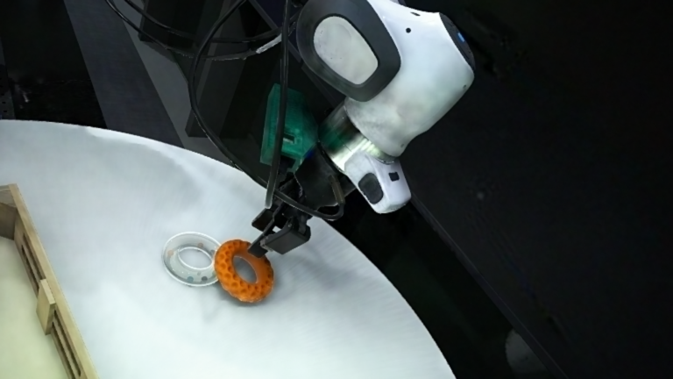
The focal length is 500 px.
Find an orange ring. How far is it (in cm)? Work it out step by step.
Position in the image: (265, 272)
Edge pixels: (217, 249), (269, 292)
Span in the image = sqrt((269 - 217)**2 + (292 - 249)**2) = 67 px
Real span ~ 8.8 cm
Depth = focal length * real span / span in the image = 500 * 8.8 / 67 = 65.7 cm
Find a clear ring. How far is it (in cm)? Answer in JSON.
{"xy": [190, 279], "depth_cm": 60.8}
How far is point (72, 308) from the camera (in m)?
0.53
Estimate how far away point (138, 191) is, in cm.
70.5
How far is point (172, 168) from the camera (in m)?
0.78
